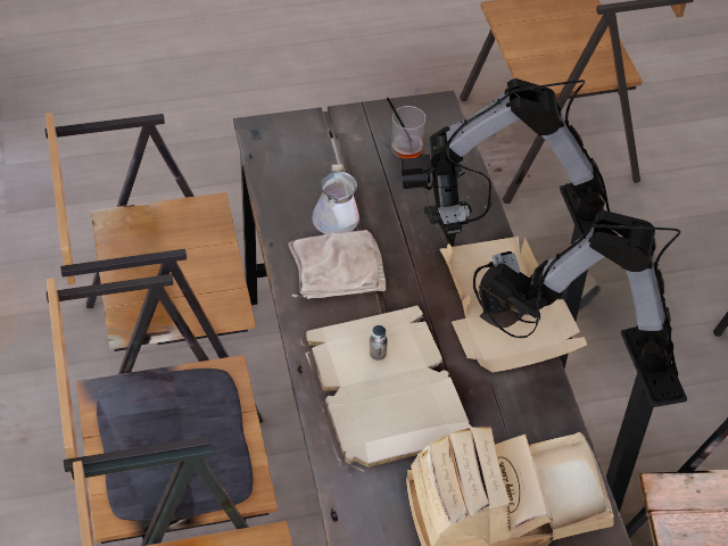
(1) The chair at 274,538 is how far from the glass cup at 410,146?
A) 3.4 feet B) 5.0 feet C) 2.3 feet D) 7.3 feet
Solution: A) 3.4 feet
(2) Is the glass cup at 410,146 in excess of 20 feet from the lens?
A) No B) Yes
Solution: A) No
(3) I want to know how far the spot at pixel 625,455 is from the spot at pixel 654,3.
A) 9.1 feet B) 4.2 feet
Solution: B) 4.2 feet
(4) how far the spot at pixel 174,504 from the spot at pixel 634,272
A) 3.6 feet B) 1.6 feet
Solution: A) 3.6 feet
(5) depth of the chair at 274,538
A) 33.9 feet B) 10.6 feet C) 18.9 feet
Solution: B) 10.6 feet
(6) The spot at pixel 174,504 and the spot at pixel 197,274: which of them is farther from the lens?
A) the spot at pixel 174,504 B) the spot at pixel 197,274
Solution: B) the spot at pixel 197,274
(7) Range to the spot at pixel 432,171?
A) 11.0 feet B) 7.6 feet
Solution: A) 11.0 feet
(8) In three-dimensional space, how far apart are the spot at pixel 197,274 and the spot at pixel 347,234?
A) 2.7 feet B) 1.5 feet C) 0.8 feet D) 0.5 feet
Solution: B) 1.5 feet
